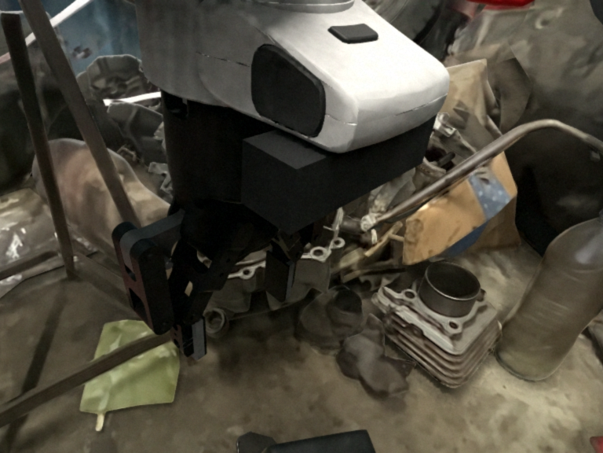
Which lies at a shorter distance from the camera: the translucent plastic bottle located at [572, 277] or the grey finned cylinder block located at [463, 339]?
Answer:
The translucent plastic bottle
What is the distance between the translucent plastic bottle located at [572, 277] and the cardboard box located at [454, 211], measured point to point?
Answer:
159 mm
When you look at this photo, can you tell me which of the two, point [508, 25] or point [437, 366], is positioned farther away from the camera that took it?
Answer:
Point [508, 25]
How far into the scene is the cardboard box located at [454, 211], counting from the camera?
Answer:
560 mm
